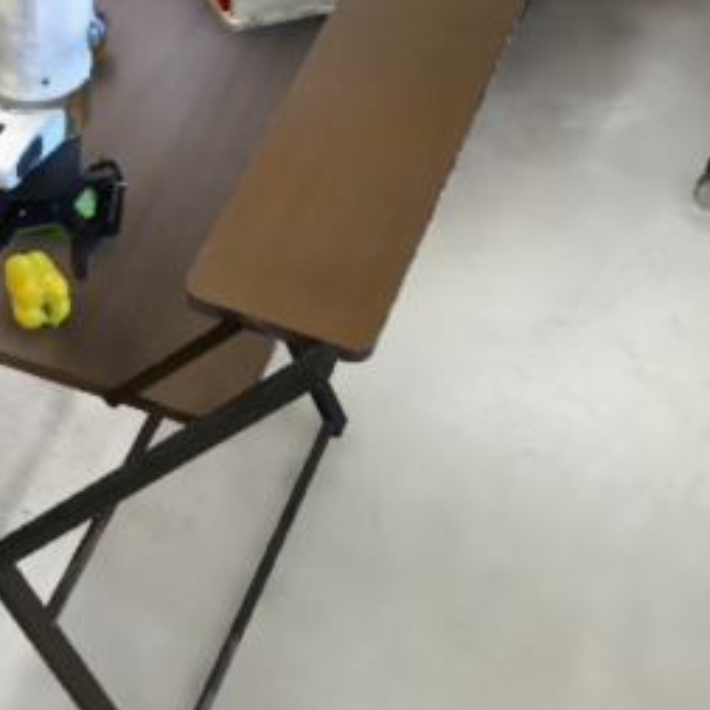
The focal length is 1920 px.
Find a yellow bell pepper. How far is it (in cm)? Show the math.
Position in the image: (32, 287)
Edges: (32, 252), (42, 322)
Size in the image = sqrt((42 - 32)**2 + (322 - 252)**2) = 71 px
Real size ~ 5.8 cm
Distance = focal length * real size / size in the image = 1920 * 5.8 / 71 = 156.8 cm
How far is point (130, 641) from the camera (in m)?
2.21
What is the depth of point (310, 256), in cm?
145.0
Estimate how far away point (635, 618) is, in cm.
230.1
